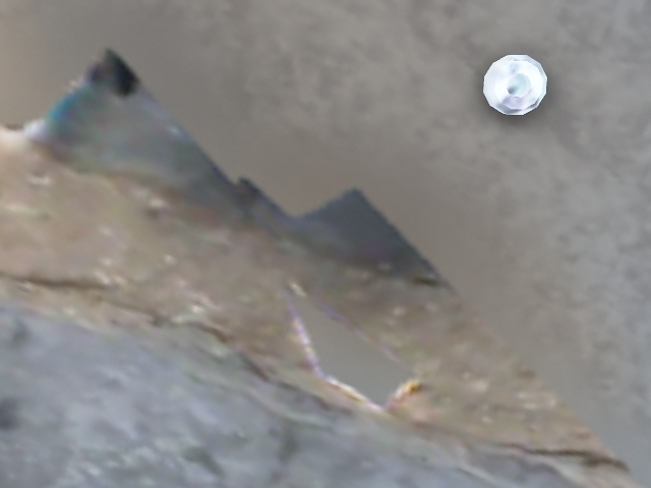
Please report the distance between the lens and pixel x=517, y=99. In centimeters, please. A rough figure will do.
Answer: Roughly 20 cm
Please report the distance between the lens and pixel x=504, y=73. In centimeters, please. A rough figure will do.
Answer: Roughly 20 cm
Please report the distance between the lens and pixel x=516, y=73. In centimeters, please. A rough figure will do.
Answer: Roughly 20 cm
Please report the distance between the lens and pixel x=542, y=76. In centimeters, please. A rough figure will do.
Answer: Roughly 20 cm
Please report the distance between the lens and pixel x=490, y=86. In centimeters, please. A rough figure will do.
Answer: Roughly 20 cm
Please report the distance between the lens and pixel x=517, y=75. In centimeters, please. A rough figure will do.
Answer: Roughly 20 cm
